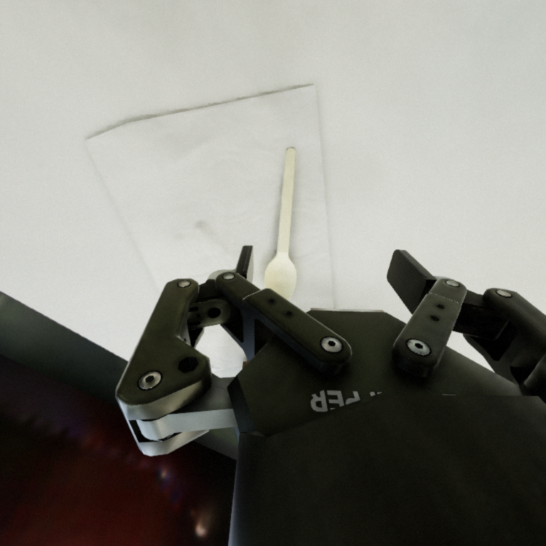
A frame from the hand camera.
[INFO] gripper approach offset of the cream plastic spoon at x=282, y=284: 2.6 inches.
[INFO] gap fingertips the spot at x=10, y=183: 10.0 inches.
[INFO] wrist frame vert delta from the gripper axis to the spot at x=316, y=92: Up by 3.7 inches.
[INFO] TCP correction for the cream plastic spoon: Left by 0.9 inches and down by 2.7 inches.
